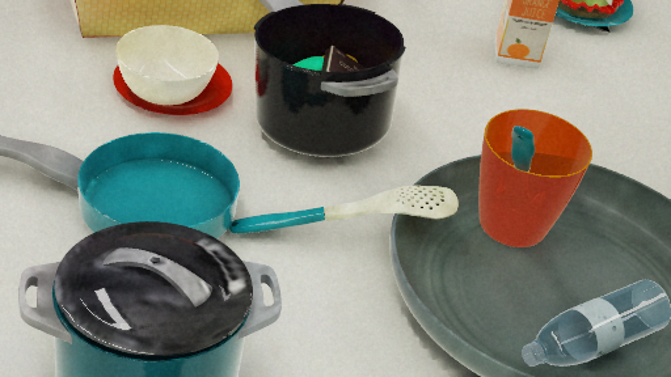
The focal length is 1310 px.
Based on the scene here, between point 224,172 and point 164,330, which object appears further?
point 224,172

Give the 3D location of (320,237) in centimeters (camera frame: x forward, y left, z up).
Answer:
(94.4, 1.1, -3.5)

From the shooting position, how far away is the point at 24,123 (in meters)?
1.000

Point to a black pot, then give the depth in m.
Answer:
[282,93], 0.975 m

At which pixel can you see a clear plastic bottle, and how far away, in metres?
[574,339], 0.842 metres

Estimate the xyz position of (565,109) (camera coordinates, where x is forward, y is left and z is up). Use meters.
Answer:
(1.127, -0.198, 0.068)

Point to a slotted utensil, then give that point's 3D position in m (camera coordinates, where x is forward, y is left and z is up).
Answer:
(264, 223), at (0.925, 0.051, -0.025)

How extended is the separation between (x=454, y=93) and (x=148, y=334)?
1.580ft

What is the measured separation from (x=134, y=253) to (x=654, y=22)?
705 millimetres

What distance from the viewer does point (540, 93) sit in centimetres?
114.1

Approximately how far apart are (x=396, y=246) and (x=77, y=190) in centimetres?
23.2

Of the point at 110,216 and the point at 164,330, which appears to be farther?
the point at 110,216

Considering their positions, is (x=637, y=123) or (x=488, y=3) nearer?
(x=637, y=123)

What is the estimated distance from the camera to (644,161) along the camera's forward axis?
42.56 inches

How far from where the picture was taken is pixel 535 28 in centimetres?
114.5

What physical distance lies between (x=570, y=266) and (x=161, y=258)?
338mm

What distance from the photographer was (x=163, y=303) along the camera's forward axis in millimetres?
729

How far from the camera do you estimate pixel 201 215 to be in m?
0.938

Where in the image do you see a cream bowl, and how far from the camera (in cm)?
(168, 55), 106.9 cm

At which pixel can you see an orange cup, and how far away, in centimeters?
(514,193), 91.1 centimeters

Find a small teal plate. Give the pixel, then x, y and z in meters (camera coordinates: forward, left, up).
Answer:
(621, 13), at (1.261, -0.276, 0.169)

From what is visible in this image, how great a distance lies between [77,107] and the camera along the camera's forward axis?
102.6cm

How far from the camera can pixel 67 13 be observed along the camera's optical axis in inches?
44.59
